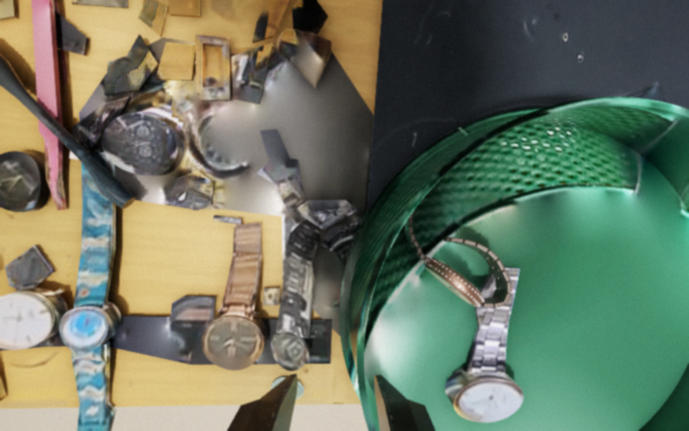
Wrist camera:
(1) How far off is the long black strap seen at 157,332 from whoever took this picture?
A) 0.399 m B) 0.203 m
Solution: B) 0.203 m
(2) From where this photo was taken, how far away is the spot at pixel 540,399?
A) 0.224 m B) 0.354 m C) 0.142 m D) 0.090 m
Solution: A) 0.224 m
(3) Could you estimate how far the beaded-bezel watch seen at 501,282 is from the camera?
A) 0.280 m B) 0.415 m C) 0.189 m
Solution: C) 0.189 m
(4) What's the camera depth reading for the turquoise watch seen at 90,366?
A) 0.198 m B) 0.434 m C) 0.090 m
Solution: A) 0.198 m
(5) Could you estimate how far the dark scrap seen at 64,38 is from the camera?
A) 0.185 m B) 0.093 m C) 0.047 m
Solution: A) 0.185 m
